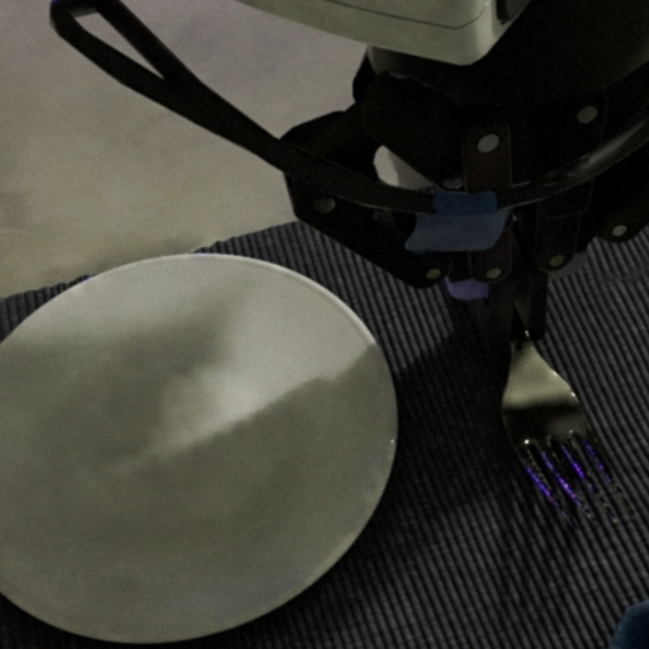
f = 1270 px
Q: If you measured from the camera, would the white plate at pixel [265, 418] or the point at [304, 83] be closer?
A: Going with the white plate at pixel [265, 418].
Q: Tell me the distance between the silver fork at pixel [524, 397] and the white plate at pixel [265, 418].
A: Best guess: 8.1 cm.
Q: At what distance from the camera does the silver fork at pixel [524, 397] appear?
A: The camera is 39.2 cm from the silver fork at pixel [524, 397].
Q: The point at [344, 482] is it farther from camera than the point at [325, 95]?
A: No
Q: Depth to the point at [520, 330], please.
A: 39.9 cm, roughly.
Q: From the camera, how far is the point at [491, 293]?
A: I'd estimate 38.2 cm.
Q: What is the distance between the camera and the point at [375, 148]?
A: Looks like 33.1 cm.
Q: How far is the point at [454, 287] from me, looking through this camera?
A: The depth is 37.7 cm.
